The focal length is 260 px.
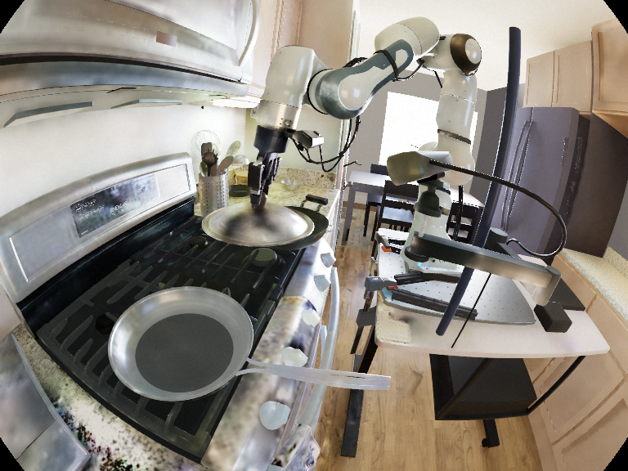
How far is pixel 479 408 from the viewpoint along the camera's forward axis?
0.682m

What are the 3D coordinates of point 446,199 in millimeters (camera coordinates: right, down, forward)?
(392, -106, 690)

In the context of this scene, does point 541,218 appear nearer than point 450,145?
No

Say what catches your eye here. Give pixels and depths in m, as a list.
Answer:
- stove grate (168, 428): 0.257 m
- pan lid (279, 222): 0.545 m
- frying pan (212, 340): 0.419 m

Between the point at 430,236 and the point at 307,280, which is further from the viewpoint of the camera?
the point at 307,280

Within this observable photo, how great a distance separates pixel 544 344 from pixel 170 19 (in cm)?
122.3

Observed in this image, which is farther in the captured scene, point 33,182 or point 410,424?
point 410,424

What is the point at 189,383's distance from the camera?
1.072 ft

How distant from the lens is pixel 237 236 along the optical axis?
0.501 m

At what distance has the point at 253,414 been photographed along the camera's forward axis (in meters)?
0.322

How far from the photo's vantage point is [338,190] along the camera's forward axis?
1.588 meters

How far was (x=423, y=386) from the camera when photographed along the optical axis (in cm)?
129.7

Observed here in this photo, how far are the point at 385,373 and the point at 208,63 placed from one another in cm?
171.5

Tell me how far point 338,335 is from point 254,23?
1764mm

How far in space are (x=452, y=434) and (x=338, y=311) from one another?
3.803 feet

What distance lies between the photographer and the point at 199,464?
23.4 centimetres

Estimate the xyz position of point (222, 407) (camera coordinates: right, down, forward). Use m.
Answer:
(-0.147, 0.275, 0.329)

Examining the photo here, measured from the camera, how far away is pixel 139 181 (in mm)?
624
